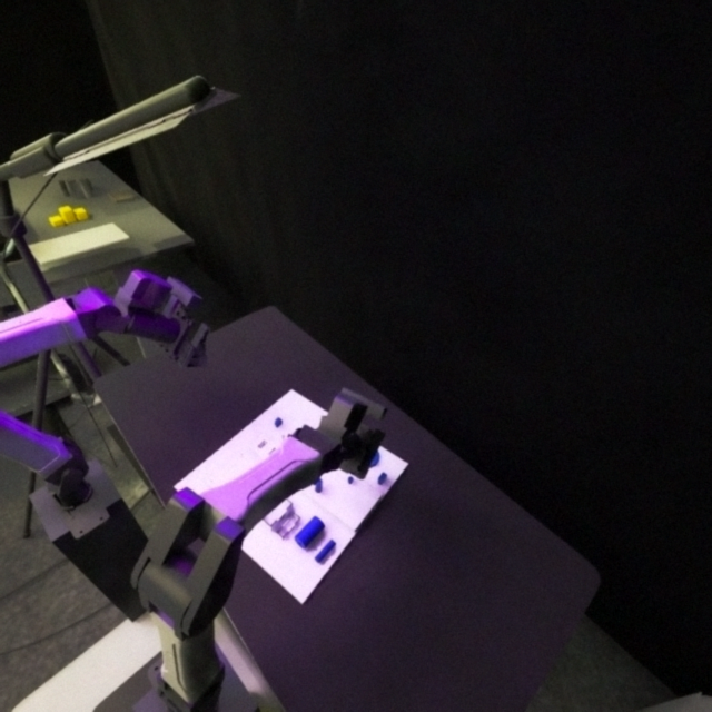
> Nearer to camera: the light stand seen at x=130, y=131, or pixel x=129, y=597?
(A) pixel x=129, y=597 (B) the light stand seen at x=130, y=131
B
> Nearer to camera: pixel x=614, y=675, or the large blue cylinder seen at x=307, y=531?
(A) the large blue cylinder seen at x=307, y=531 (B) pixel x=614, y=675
A
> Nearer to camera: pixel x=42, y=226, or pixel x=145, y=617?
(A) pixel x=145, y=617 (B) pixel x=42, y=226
A
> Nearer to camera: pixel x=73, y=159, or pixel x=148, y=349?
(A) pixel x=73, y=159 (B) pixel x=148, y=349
A
